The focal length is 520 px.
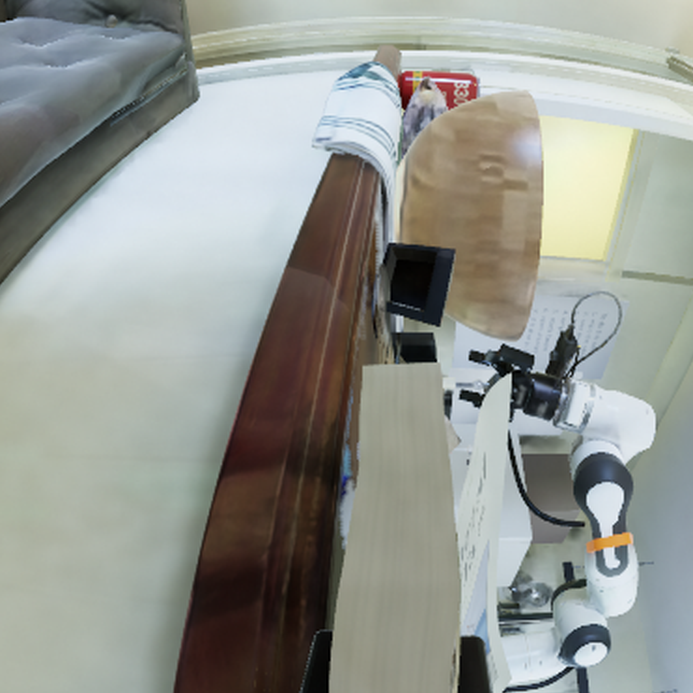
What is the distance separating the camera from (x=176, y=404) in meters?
0.297

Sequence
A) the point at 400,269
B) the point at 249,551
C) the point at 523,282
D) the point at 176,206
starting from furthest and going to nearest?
the point at 176,206 → the point at 523,282 → the point at 400,269 → the point at 249,551

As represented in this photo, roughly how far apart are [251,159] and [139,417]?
15.44 inches

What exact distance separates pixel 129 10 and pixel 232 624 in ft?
2.962

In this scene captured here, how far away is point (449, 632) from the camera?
0.269ft

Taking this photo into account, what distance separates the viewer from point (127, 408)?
0.981 ft

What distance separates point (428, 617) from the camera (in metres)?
0.085

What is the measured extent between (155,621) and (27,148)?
453 millimetres

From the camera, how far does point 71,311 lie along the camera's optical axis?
0.389 m

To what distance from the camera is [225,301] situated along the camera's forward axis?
1.209 ft

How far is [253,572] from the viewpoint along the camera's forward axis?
0.138 metres

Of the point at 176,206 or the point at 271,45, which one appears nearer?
the point at 176,206

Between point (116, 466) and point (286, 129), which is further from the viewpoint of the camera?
point (286, 129)

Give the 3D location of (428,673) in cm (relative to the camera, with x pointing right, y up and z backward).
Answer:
(1.3, -5.5, -7.5)

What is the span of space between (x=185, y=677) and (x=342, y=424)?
107 millimetres

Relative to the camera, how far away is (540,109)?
773mm

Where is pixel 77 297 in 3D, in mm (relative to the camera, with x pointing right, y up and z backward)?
(-229, 48, -403)
